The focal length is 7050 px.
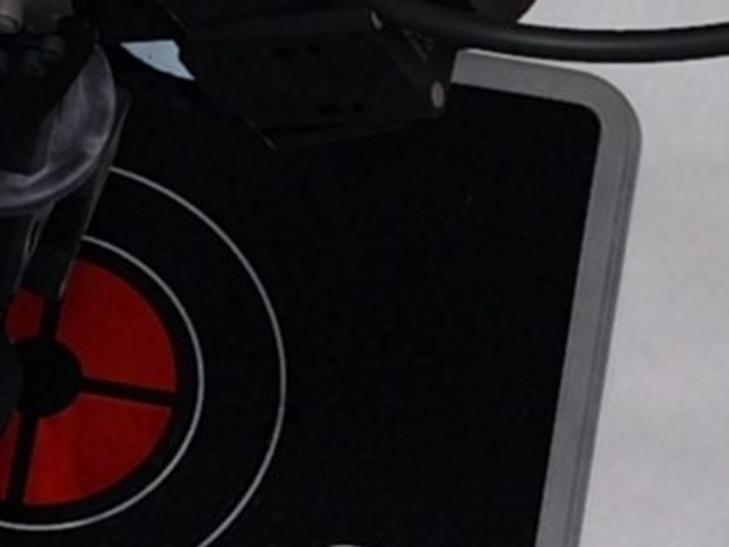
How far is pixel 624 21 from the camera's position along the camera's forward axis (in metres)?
1.352

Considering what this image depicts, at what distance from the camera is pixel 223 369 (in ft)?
4.306

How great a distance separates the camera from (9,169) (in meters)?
1.132

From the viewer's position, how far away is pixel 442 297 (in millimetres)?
1321

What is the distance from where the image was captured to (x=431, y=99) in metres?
1.047

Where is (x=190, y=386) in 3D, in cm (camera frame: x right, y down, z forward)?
(-3.2, 2.1, 131.1)

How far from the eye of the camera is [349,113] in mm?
1052

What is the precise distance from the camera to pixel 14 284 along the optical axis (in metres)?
1.170

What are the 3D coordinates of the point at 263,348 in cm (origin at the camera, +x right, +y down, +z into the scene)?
(-1.9, 1.4, 131.5)

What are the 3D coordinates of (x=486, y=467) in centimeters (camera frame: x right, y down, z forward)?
(2.3, 3.6, 130.7)

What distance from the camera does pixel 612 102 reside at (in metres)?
1.339

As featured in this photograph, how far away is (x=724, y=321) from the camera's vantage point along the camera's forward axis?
132.6 centimetres
